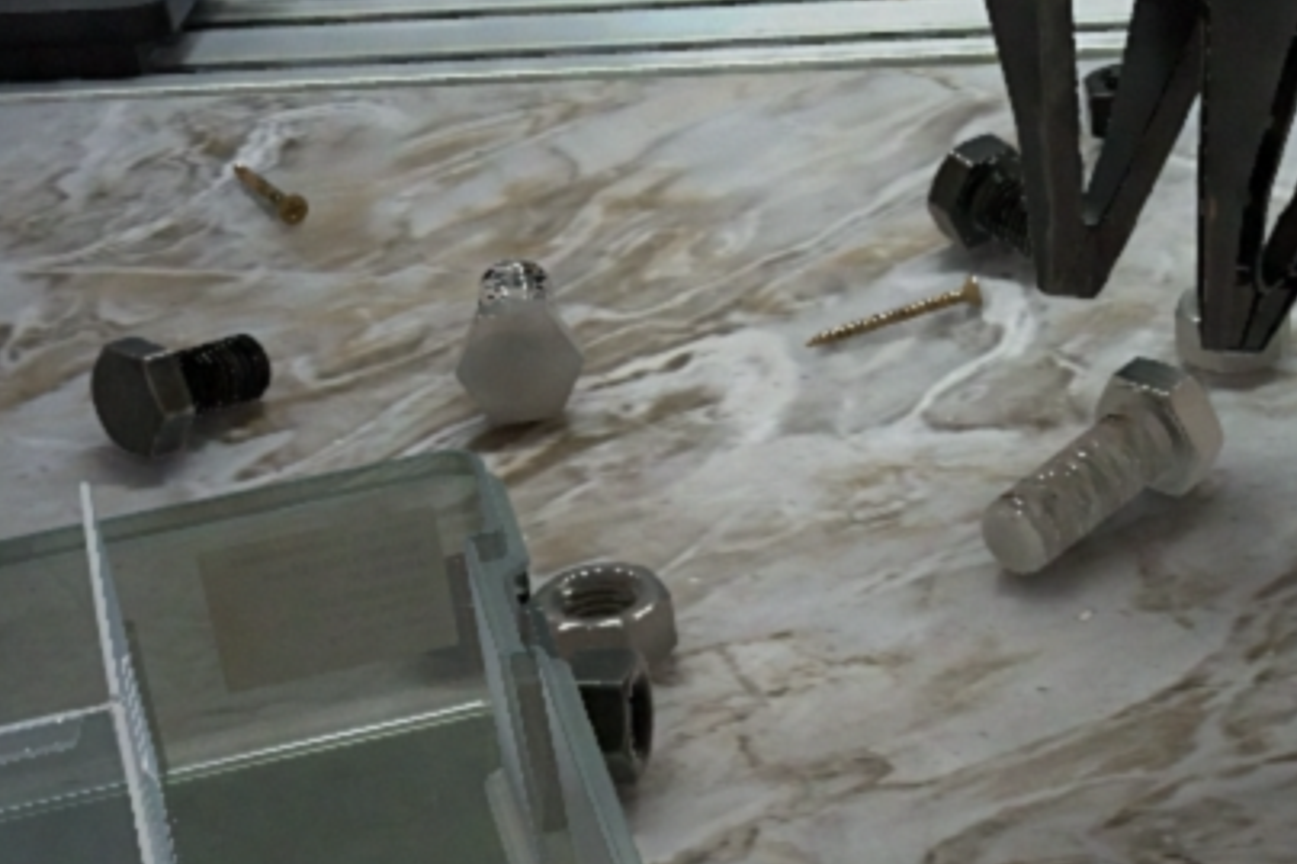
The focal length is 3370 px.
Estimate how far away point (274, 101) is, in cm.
84.9
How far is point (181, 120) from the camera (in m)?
0.843
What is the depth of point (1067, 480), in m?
0.624
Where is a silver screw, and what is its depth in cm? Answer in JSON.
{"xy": [1083, 489], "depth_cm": 62.4}
